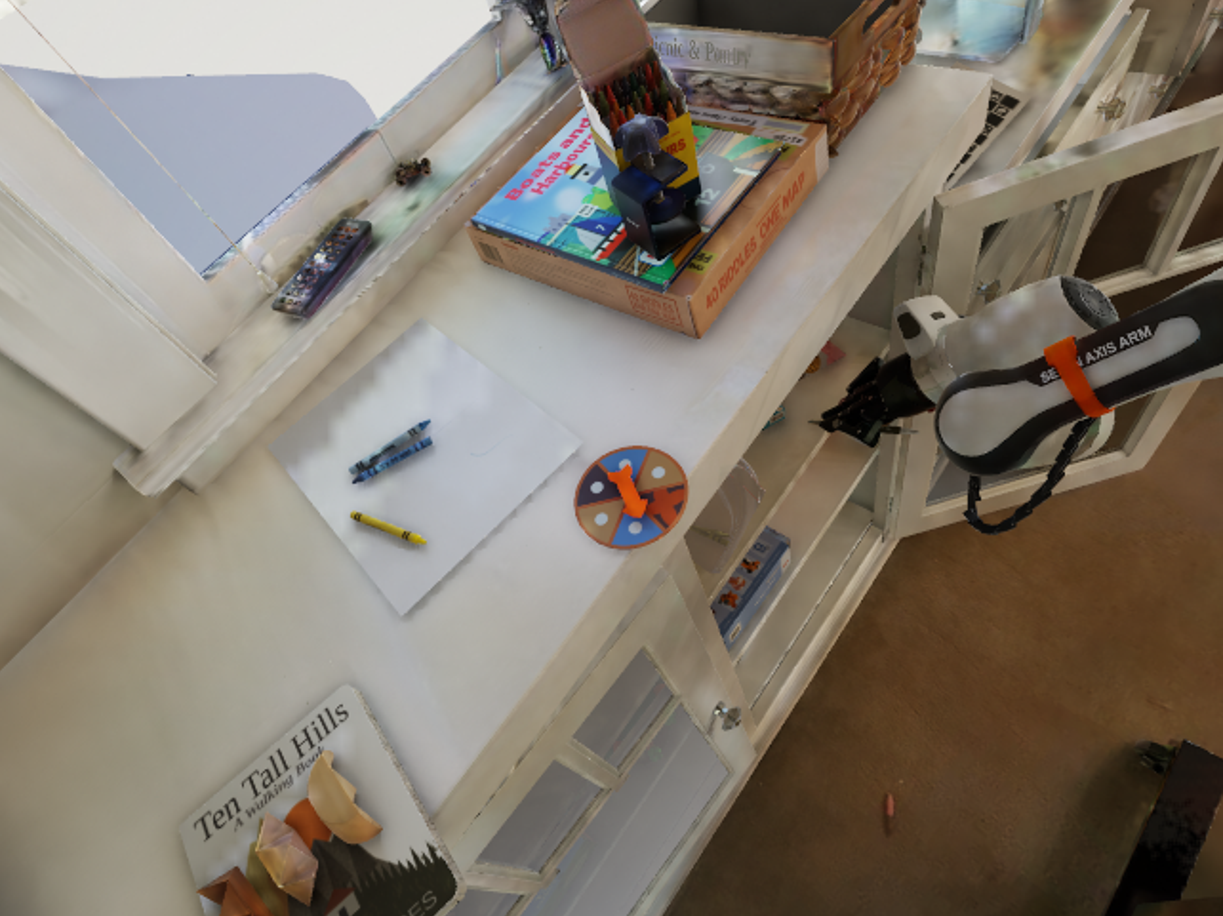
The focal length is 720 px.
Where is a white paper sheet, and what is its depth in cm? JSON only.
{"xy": [448, 475], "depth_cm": 66.8}
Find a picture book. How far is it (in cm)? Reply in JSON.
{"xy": [547, 185], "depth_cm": 76.4}
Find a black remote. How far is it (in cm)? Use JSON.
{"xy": [301, 305], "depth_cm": 72.6}
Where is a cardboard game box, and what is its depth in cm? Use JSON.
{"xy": [799, 166], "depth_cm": 69.1}
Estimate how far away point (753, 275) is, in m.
0.693
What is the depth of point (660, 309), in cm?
66.8
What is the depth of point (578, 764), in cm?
71.2
